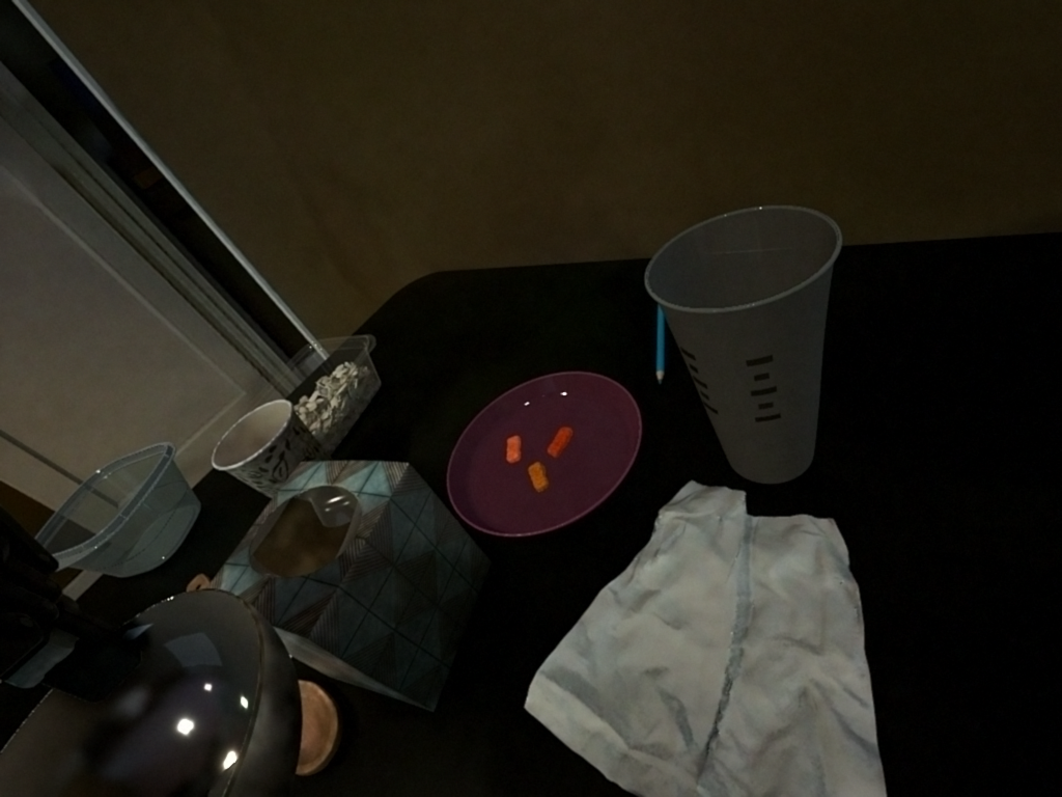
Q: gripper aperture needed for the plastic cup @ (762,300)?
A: ~85 mm
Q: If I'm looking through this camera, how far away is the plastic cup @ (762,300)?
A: ~236 mm
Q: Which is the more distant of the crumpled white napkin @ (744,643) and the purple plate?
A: The purple plate
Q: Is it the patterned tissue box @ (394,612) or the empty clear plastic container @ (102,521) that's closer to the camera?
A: The patterned tissue box
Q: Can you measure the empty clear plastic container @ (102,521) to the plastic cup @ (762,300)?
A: ~792 mm
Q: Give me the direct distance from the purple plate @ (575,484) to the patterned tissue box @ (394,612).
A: ~179 mm
